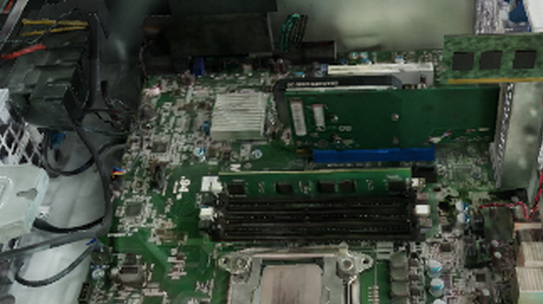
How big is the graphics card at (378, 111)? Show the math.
Real size ≈ 15.8 cm
Edges: (277, 114), (497, 108)
Apparent size = √((497 - 277)² + (114 - 108)²) = 220 px
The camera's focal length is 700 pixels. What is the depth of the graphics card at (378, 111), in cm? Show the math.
Depth = focal length · real size / apparent size = 700 · 15.8 / 220 = 50.3 cm
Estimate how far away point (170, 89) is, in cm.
60.3
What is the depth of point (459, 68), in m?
0.339
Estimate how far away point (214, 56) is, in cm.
63.7
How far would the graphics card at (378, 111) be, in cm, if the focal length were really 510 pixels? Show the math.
Depth = focal length · real size / apparent size = 510 · 15.8 / 220 = 36.6 cm
